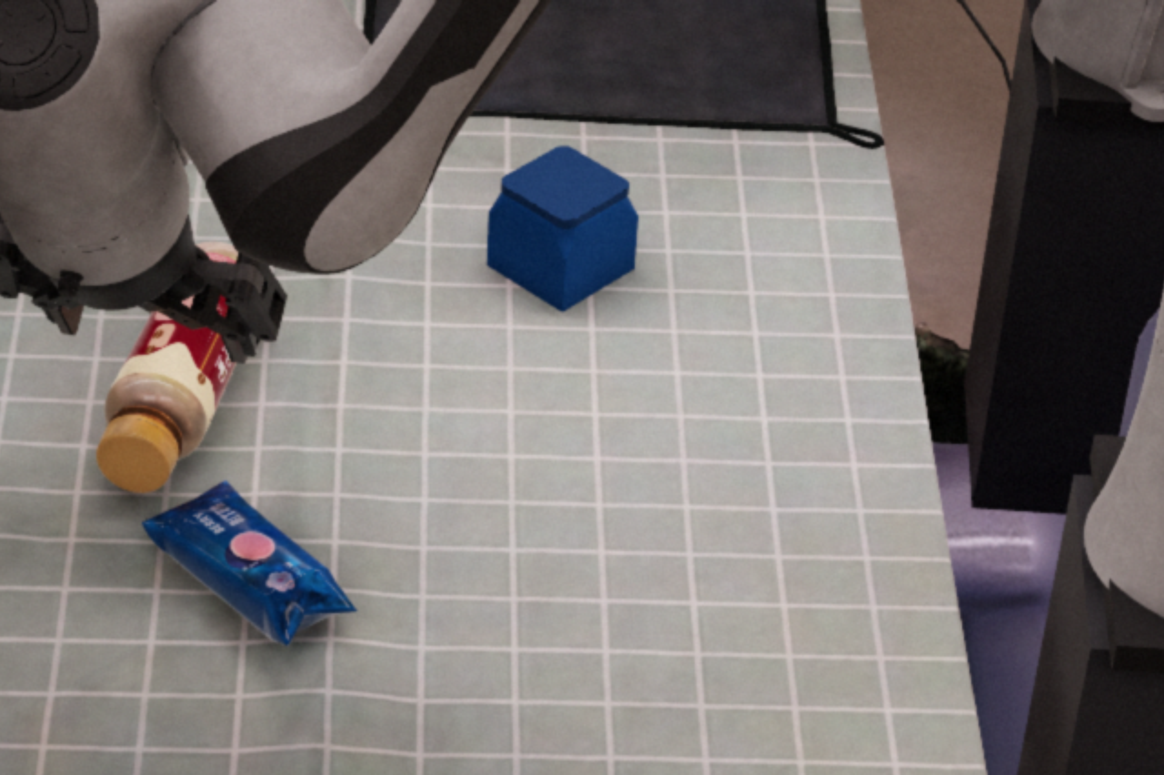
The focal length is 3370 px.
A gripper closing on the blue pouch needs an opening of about 0.05 meters.
